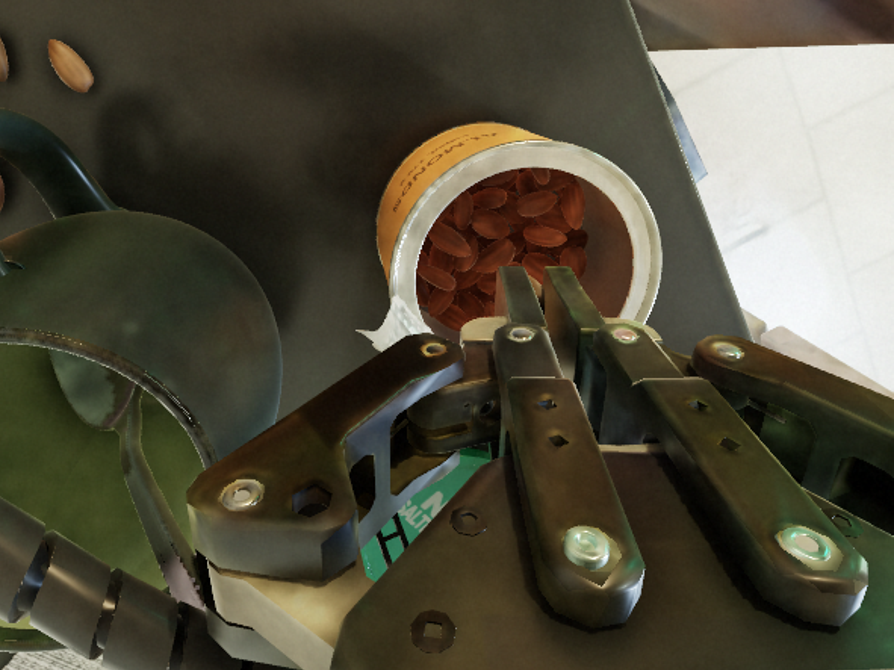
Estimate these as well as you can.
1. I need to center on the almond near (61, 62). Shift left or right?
Left.
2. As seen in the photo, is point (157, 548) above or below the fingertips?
Below.
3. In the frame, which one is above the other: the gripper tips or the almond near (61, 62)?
The almond near (61, 62).
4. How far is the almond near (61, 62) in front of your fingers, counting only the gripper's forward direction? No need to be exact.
0.06 m.
